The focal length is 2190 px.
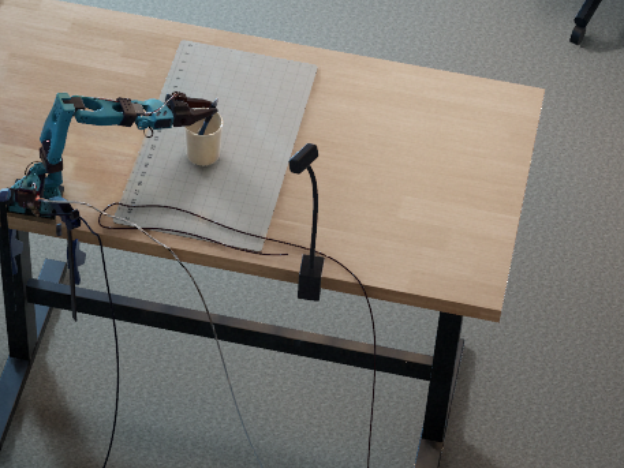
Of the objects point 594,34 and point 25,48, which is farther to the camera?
point 594,34

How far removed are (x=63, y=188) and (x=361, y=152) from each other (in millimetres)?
618

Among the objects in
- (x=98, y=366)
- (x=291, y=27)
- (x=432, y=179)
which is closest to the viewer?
(x=432, y=179)

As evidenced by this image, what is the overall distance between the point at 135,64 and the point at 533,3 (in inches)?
69.86

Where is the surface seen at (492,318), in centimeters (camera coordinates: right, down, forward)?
(35.4, 16.6, 430.5)

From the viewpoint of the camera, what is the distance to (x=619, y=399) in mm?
5261

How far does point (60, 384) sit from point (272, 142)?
101.9 centimetres

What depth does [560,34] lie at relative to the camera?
19.808 ft

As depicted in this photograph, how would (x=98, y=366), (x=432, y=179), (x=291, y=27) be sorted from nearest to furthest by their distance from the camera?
(x=432, y=179)
(x=98, y=366)
(x=291, y=27)

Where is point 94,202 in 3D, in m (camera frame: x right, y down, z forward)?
(-0.437, -0.063, 4.414)

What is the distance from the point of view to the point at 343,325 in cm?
537.0

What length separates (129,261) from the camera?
5472mm

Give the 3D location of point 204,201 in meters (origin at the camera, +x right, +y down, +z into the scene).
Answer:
(-0.218, -0.066, 4.426)

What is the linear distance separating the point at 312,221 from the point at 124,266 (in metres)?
1.156

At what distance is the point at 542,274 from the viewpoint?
5495 millimetres

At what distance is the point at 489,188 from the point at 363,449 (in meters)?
0.919

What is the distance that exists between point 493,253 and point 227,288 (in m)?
1.202

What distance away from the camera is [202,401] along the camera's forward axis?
5.209 metres

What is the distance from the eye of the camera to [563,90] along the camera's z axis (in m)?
5.903

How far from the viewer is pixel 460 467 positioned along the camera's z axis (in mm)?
5119

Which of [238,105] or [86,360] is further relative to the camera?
[86,360]

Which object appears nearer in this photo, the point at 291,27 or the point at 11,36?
the point at 11,36

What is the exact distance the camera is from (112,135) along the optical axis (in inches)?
178.48
